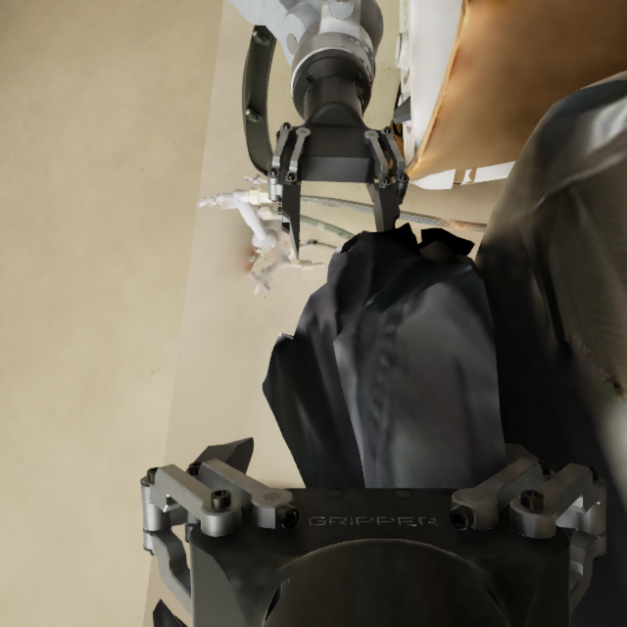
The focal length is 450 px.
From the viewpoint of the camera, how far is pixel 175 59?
1305 millimetres

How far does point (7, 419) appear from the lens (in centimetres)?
109.0

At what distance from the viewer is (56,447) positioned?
1018mm

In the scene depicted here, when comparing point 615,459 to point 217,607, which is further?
point 615,459

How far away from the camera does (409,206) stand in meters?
0.919

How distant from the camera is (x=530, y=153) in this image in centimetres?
23.5

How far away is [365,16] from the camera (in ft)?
1.395

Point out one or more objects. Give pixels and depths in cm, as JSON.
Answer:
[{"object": "thin grey hose", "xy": [440, 221], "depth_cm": 75.9}, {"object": "white double tap", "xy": [247, 202], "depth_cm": 86.2}]

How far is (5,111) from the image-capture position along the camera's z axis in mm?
1511

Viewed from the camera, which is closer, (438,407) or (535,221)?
(438,407)

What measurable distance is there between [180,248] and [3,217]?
2.198 ft

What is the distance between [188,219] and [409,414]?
1031mm

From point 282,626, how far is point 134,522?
0.970 metres

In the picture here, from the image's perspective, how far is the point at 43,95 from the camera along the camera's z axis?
1466 mm

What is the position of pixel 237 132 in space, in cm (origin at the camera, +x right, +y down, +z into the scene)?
(-19.2, -45.7, 113.7)

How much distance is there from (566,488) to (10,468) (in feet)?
4.074

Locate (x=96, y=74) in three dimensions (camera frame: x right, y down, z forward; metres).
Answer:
(-0.679, -0.747, 1.407)
